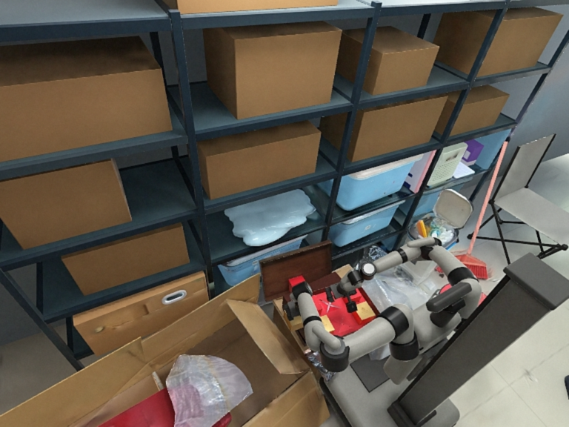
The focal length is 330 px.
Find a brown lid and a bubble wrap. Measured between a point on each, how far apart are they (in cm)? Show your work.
Brown lid: pixel (294, 263), depth ≈ 177.7 cm
Bubble wrap: pixel (199, 385), depth ≈ 140.7 cm
Offset in the image plane ≈ 61.7 cm
Depth offset = 177.7 - 140.7 = 37.0 cm
Total distance = √(offset in the image plane² + depth offset²) = √(61.7² + 37.0²) = 71.9 cm
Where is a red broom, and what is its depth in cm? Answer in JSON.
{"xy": [469, 262], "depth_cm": 229.5}
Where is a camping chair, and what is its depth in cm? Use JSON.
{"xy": [513, 198], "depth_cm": 245.1}
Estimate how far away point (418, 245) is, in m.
1.394
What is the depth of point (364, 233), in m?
2.038
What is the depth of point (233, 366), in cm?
149.5
